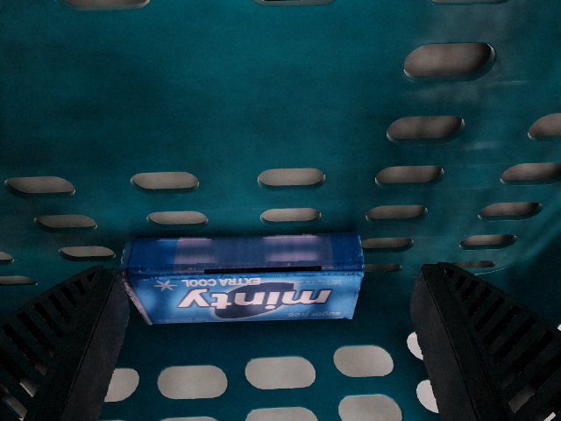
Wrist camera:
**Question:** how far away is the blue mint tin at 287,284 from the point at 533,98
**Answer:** 8.7 centimeters

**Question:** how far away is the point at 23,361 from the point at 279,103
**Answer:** 8.9 centimeters

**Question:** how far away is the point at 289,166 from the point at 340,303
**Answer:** 5.7 centimeters

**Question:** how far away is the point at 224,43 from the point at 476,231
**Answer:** 10.8 centimeters

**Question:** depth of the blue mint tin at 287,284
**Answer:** 13.6 centimeters

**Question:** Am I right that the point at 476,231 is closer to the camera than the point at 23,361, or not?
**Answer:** No

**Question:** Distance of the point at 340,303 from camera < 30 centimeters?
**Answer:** Yes

